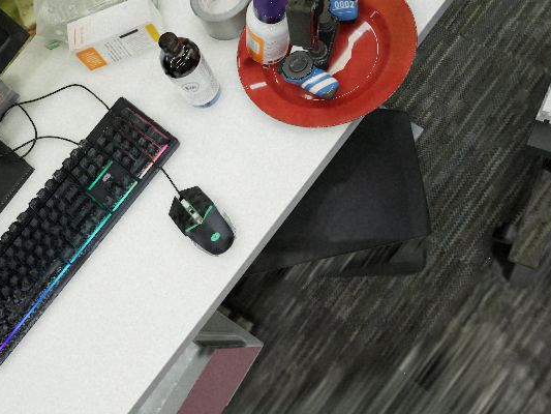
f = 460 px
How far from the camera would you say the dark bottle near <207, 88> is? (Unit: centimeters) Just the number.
66.4
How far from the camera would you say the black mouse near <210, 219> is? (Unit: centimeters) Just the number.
61.9
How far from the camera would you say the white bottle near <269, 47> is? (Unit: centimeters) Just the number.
64.1
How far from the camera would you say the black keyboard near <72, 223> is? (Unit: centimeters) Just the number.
67.1
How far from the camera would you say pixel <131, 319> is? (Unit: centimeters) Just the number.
64.2
